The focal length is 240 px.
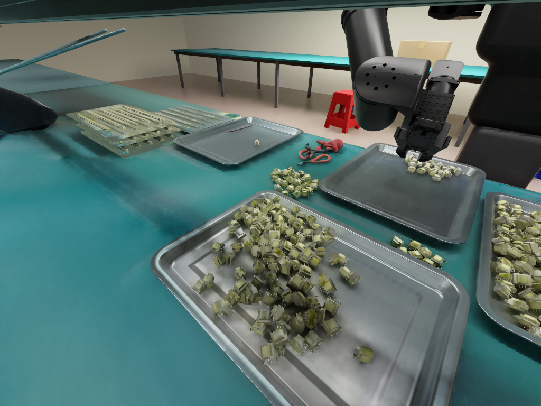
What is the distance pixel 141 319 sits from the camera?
0.991 ft

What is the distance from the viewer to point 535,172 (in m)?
0.633

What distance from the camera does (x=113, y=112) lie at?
0.831 metres

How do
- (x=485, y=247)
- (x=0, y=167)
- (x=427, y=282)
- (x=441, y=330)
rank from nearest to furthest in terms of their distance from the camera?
(x=441, y=330), (x=427, y=282), (x=485, y=247), (x=0, y=167)

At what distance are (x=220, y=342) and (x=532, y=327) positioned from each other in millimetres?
369

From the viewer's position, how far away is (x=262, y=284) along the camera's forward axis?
33.1 centimetres

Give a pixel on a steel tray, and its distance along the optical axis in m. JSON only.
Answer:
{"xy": [408, 192], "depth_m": 0.554}

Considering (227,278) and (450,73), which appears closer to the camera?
(227,278)

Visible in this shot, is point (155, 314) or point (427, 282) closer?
point (155, 314)

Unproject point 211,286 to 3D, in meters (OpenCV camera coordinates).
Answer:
(-0.085, 0.120, 0.341)

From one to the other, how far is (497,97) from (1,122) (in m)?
1.503

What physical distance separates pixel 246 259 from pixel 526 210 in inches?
23.35

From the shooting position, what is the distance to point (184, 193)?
0.539 m

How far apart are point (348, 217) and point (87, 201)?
0.551 m

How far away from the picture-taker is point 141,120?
0.762m

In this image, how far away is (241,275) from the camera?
338mm

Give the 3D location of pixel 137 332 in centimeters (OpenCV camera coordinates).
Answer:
(-16.2, 15.7, 28.9)

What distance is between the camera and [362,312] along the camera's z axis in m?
0.312
